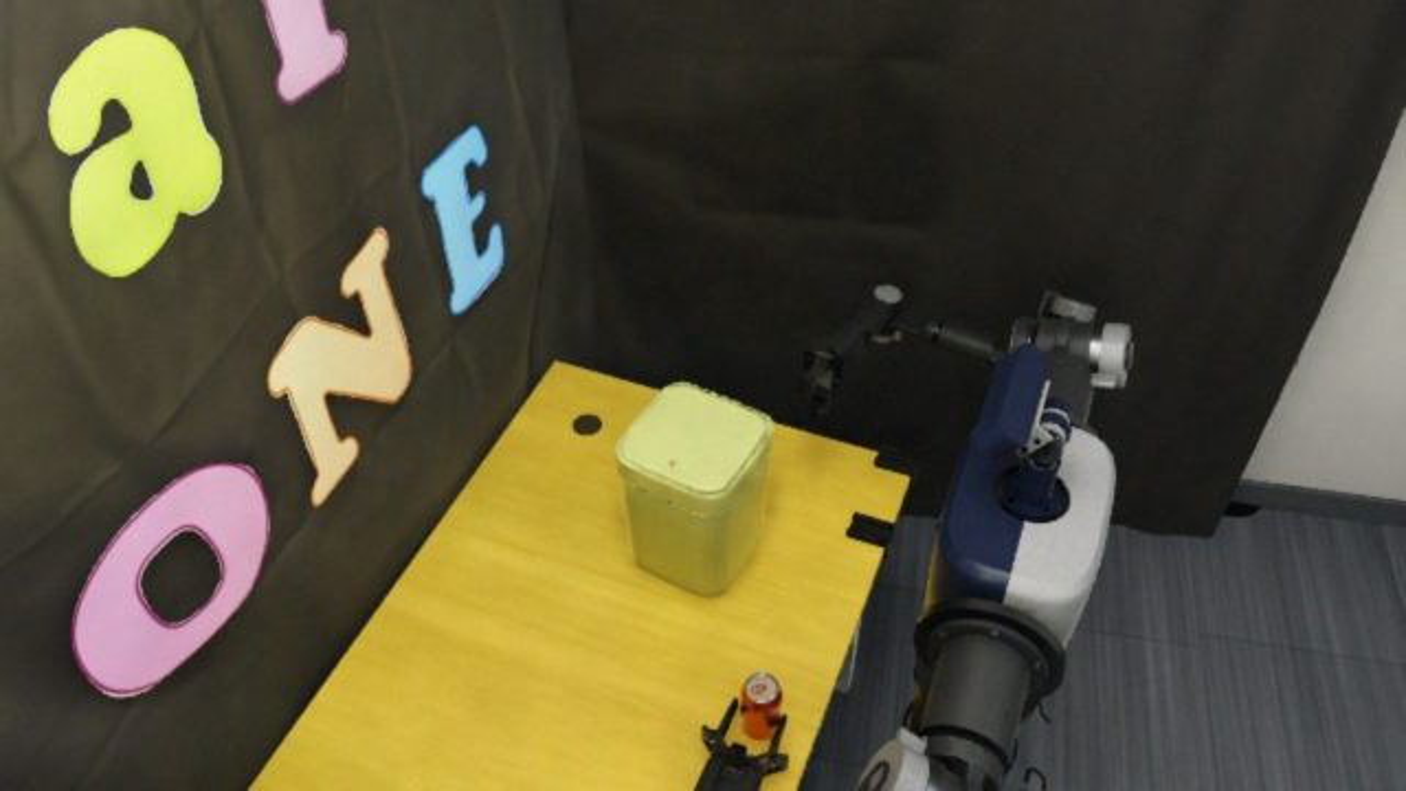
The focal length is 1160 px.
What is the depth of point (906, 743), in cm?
124.2
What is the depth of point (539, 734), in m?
1.849
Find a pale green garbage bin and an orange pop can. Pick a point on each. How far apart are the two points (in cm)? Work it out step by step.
Pale green garbage bin: at (699, 521), depth: about 186.6 cm
Orange pop can: at (759, 691), depth: about 177.6 cm
Difference in the image plane: about 26.5 cm
Depth difference = 186.6 - 177.6 = 9.0 cm
Straight-line distance = sqrt(difference in the image plane^2 + depth difference^2) = sqrt(26.5^2 + 9.0^2) = 28.0 cm
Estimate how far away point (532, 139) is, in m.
2.100
